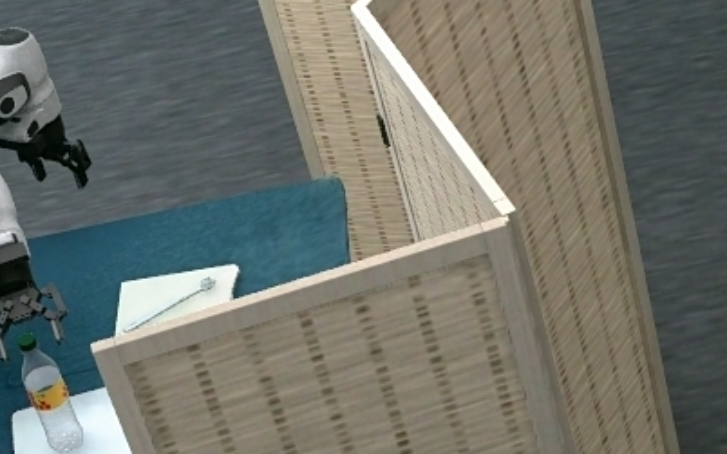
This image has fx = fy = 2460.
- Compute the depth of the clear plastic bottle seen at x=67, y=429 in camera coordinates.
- 4.09 m
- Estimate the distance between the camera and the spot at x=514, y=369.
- 2.94 m
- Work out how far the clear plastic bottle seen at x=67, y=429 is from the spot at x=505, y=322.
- 1.38 m
